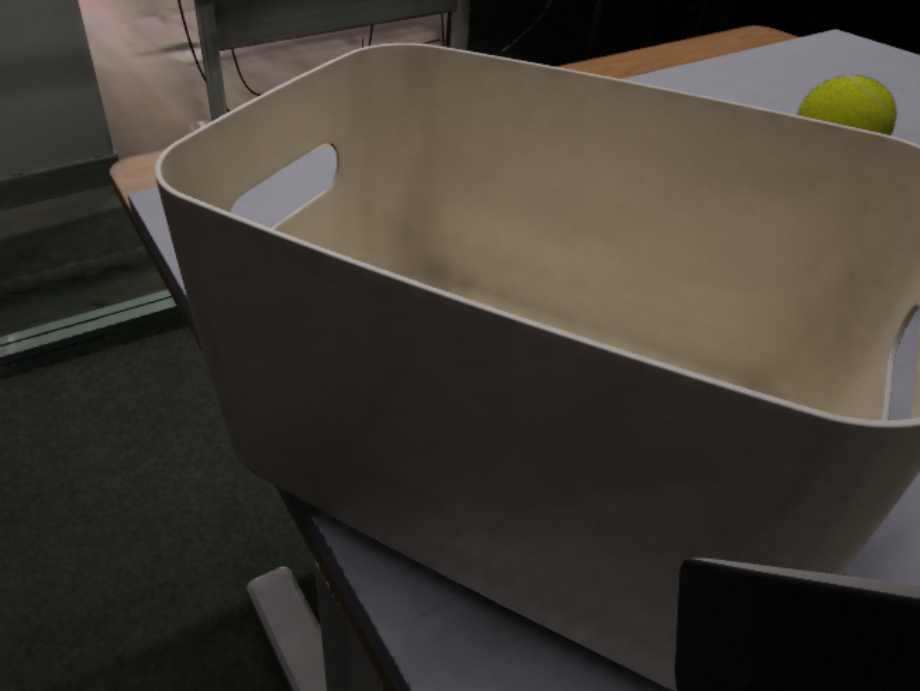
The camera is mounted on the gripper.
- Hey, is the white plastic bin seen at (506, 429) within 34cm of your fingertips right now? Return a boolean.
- true
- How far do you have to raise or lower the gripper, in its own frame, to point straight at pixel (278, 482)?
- 7.1cm down
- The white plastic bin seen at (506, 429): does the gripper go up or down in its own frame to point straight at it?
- down
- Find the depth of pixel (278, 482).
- about 32.8cm
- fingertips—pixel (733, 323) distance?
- about 33.5cm
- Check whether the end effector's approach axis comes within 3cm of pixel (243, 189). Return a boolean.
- false
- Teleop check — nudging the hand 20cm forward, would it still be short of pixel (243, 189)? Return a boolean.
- true
